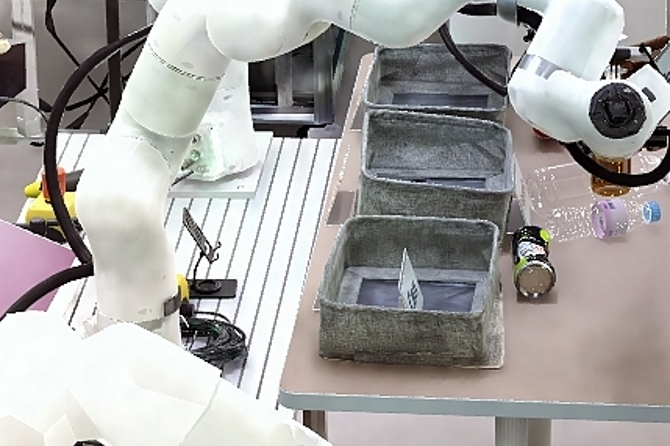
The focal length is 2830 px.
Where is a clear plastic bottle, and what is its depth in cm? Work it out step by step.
Location: (605, 225)
Edges: (545, 227), (651, 212)
Apparent size = sqrt((651 - 545)^2 + (227 - 212)^2) = 107 px
Real size: about 15.8 cm
Depth = focal length * real size / apparent size = 2830 * 15.8 / 107 = 417.9 cm
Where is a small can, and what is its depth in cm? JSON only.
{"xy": [528, 244], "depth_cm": 395.4}
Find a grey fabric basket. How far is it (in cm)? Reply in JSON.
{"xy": [444, 269], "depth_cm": 396.3}
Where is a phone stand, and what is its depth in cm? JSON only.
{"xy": [214, 286], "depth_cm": 424.7}
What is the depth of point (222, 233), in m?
4.440
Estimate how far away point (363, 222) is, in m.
3.955
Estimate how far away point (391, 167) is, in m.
4.286
